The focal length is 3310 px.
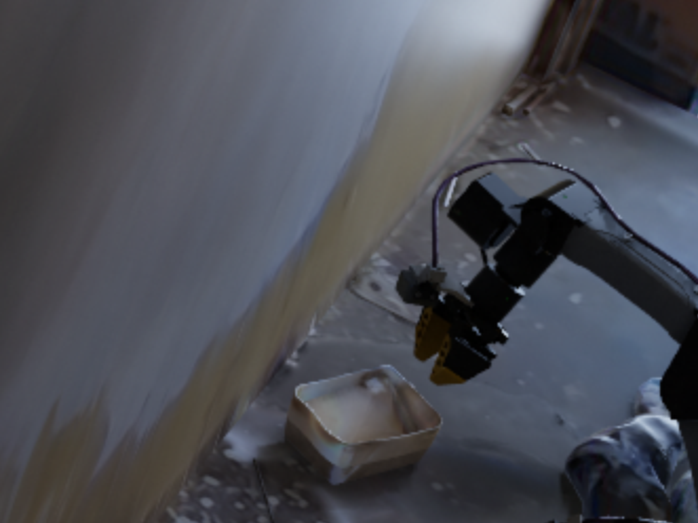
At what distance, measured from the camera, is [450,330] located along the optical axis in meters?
3.772

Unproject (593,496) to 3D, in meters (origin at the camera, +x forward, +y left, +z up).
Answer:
(4.005, -0.296, -0.285)

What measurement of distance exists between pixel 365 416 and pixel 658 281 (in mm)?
481

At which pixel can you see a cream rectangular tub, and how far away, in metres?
[376, 418], 3.996 metres

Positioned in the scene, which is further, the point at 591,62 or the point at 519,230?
the point at 591,62

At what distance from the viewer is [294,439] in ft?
12.967

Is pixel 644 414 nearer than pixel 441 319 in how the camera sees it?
No

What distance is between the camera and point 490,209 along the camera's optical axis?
12.397ft

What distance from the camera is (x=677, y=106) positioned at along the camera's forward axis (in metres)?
5.005

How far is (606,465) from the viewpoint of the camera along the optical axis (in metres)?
4.031

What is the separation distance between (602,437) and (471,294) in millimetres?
388

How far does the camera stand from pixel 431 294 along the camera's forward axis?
12.309ft

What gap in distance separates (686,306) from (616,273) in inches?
3.66

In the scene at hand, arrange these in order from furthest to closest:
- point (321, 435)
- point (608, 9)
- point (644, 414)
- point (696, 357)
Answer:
point (608, 9) > point (644, 414) > point (321, 435) > point (696, 357)

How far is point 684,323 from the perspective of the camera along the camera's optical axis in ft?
12.017

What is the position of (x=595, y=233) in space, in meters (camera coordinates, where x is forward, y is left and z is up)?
(3.700, -0.276, 0.032)

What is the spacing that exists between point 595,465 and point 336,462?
0.346 m

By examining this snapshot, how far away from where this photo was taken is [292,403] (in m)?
3.937
